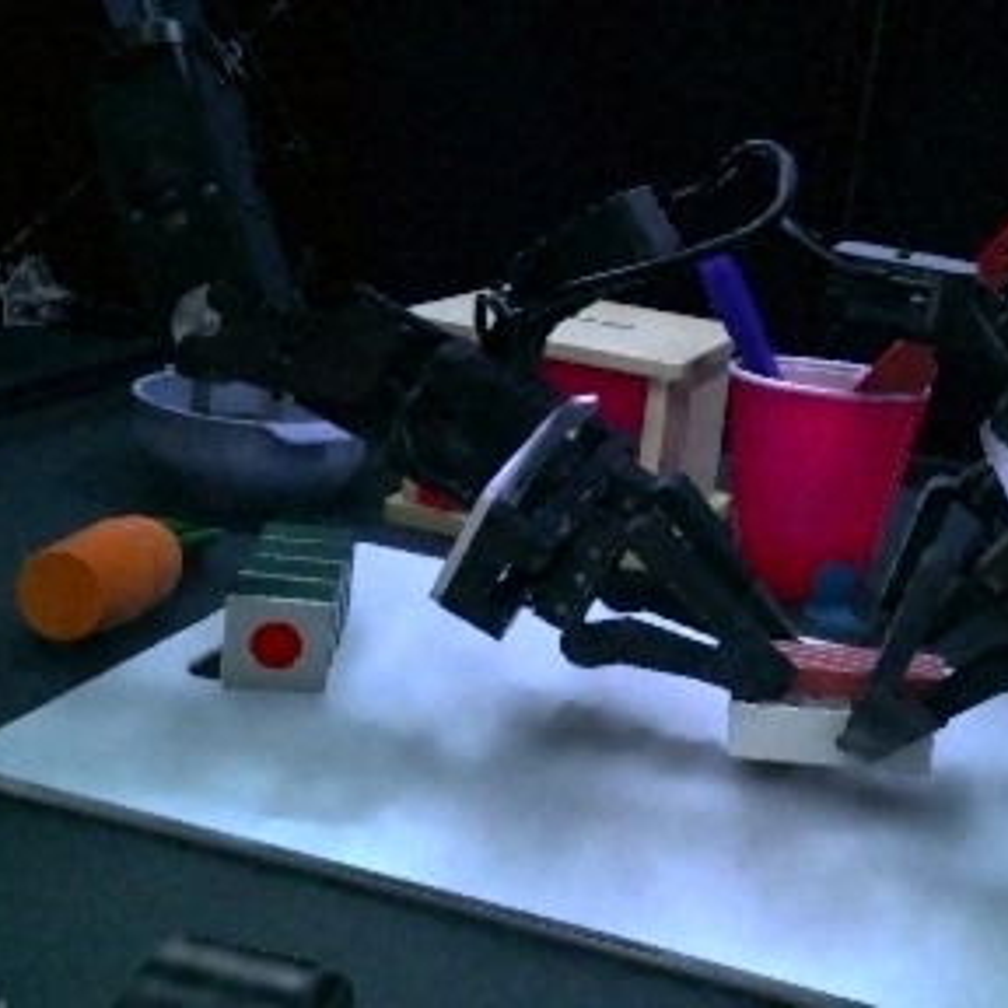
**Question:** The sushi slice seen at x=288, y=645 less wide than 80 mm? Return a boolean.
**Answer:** true

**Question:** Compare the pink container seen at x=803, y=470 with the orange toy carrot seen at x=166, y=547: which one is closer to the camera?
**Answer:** The orange toy carrot.

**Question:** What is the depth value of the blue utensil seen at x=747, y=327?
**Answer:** Estimated at 734 mm.

